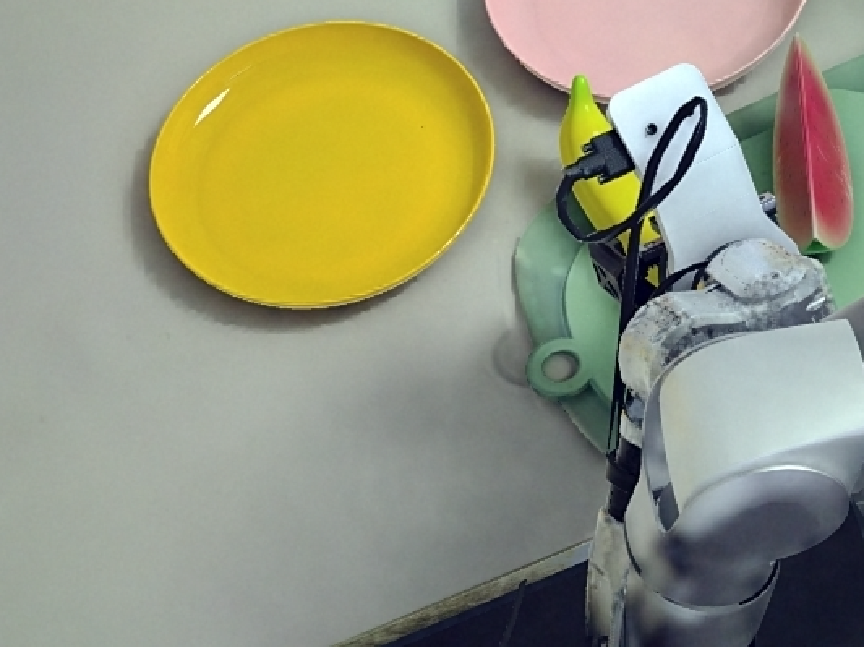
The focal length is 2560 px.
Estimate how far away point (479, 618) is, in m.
2.16
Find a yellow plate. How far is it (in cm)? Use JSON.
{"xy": [355, 171], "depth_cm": 145.8}
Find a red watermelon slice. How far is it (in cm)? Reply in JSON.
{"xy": [806, 179], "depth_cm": 134.6}
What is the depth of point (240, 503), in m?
1.36
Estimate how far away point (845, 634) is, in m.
2.11
